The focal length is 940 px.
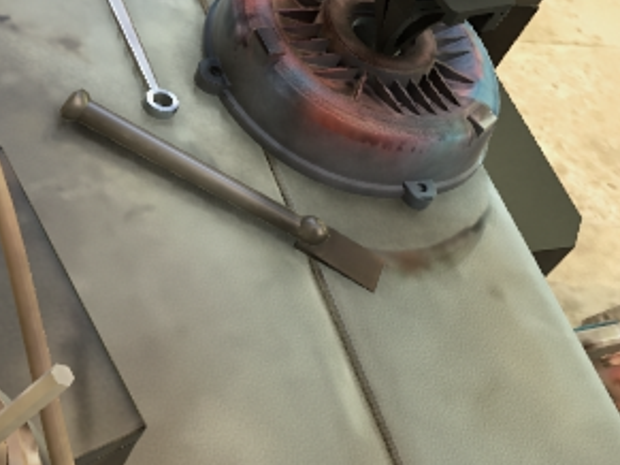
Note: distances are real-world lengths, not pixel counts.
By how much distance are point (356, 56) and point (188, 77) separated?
0.386 ft

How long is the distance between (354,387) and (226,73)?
239mm

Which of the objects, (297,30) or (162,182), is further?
(297,30)

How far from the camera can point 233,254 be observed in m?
0.589

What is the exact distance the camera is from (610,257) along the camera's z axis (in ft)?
6.840

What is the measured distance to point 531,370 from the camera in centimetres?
62.5

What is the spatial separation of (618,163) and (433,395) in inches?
75.03

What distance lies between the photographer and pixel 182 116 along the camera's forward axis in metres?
0.643

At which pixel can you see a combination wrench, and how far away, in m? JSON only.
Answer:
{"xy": [171, 103], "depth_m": 0.636}

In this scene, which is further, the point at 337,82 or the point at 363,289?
the point at 337,82

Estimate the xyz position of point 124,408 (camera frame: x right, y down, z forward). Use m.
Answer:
(-0.072, 0.070, 0.392)

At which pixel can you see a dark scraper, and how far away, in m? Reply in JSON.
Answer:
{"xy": [113, 126], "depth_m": 0.593}

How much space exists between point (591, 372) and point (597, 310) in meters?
1.381

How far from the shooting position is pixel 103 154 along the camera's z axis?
59.8 centimetres

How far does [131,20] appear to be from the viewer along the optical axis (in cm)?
67.4

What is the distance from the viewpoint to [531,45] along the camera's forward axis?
250.1cm

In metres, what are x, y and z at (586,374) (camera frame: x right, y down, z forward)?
(0.193, 0.100, 0.642)

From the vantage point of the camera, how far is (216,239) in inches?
23.28
